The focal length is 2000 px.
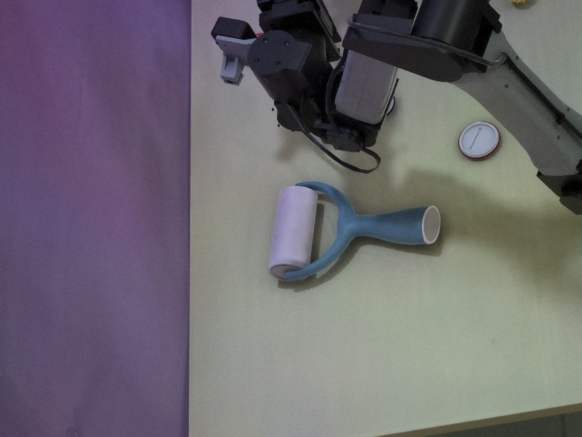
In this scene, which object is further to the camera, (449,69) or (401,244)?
(401,244)

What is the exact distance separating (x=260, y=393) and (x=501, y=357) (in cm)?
28.1

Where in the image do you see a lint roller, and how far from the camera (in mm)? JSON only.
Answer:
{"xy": [389, 229], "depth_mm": 2286}

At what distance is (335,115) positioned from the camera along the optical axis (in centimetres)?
216.7

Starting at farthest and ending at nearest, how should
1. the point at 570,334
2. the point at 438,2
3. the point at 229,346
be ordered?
the point at 229,346 > the point at 570,334 > the point at 438,2

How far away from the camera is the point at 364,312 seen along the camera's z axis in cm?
228.1

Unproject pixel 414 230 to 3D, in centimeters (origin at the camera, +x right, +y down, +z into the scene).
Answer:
(13.9, 1.3, 226.8)

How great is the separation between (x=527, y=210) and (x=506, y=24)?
0.856 ft

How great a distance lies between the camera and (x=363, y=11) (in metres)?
2.005

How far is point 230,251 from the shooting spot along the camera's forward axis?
93.84 inches

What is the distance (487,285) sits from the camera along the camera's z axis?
7.363ft

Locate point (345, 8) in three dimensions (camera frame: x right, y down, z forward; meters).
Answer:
(0.068, -0.262, 2.503)

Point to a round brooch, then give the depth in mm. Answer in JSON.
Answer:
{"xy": [473, 143], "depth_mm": 2335}

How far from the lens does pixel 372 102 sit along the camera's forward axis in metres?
2.123

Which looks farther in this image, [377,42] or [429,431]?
[429,431]

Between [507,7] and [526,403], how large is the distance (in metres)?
0.524

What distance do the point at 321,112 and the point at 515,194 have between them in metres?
0.260

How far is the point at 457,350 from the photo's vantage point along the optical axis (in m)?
2.217

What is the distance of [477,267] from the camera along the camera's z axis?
2.260 meters
